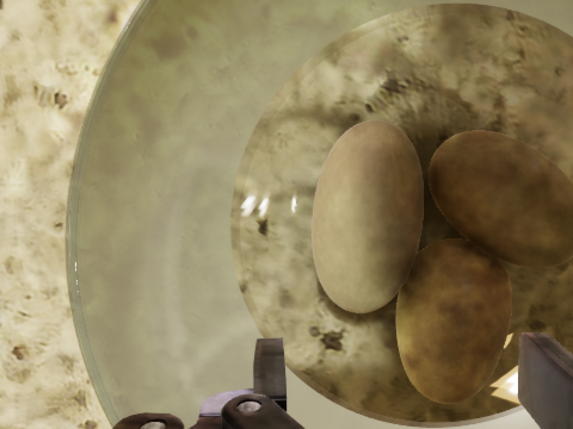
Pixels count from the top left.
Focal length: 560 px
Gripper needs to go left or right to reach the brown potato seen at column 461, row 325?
The brown potato seen at column 461, row 325? right.

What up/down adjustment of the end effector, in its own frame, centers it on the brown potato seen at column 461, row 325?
It's 0.6 in down.

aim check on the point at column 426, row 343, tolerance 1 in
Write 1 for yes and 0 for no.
0

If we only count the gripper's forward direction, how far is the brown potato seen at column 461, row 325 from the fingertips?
Roughly 2.7 in ahead of the tips.

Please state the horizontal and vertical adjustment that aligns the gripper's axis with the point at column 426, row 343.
Shift 1.1 in right and 1.0 in down.

